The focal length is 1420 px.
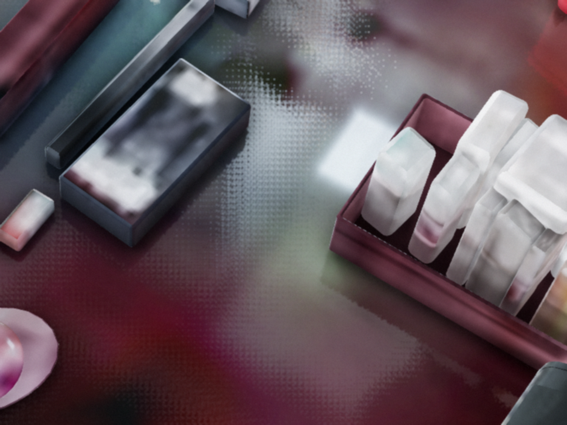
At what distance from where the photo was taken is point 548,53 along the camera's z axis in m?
0.85

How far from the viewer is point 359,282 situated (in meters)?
0.76

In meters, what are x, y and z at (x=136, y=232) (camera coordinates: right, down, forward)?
(-0.077, 0.011, 0.744)

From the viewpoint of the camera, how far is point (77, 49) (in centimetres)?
81.7

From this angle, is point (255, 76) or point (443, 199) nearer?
point (443, 199)

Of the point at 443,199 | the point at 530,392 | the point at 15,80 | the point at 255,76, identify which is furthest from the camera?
the point at 255,76

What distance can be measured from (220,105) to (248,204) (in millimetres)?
56

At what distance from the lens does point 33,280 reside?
0.74 metres

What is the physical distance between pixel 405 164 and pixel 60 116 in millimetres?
202

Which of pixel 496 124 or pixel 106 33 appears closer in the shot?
pixel 496 124

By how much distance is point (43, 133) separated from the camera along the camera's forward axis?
0.79m

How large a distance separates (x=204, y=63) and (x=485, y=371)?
241mm

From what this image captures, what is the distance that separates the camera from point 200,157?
76.3 centimetres

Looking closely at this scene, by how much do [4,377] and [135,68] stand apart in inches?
7.68

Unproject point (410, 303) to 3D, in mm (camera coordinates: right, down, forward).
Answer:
(68, 49, 755)

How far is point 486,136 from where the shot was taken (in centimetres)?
72.1

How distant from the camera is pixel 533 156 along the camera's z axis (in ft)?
2.32
